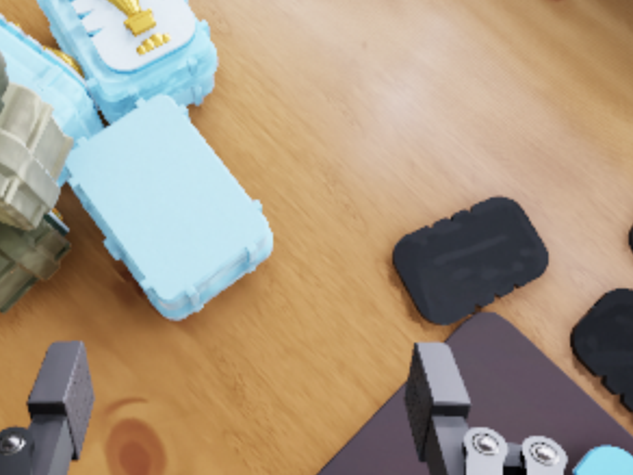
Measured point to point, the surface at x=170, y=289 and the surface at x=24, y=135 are 9.4 cm apart.
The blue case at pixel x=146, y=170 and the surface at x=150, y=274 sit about 5.1 cm from each other.
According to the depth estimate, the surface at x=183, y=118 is 31.7 cm from the camera.
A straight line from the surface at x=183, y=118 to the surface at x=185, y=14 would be 5.8 cm long.
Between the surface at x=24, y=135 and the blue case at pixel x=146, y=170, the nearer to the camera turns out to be the surface at x=24, y=135.
